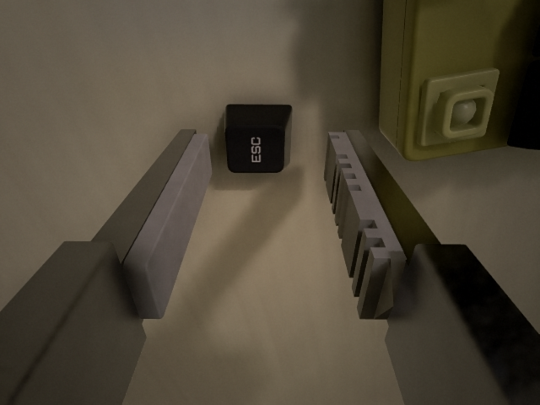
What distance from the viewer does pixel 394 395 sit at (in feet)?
0.576

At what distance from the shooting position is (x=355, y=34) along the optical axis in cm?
7.8

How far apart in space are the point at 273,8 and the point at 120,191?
70mm

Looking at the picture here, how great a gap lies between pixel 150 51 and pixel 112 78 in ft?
0.042

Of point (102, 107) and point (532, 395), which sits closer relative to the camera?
point (532, 395)

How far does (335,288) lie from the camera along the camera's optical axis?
12.8cm

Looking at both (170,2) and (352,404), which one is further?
(352,404)

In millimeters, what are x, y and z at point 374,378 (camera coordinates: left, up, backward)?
(-54, -90, -166)

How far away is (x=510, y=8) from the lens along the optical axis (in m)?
0.060

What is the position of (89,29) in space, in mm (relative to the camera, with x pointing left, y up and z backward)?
(43, 42, -78)

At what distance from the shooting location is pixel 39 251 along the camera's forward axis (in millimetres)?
117

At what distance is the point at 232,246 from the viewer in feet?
0.381

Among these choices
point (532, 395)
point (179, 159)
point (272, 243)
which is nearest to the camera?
point (532, 395)

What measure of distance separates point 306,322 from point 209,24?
11.8 centimetres

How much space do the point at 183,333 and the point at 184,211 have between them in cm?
10.8

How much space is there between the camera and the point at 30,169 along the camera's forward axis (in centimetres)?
9.9

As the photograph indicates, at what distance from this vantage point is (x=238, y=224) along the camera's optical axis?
11.0 centimetres

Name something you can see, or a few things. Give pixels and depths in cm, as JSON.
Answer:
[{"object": "black esc keycap", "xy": [246, 136], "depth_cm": 8.2}]
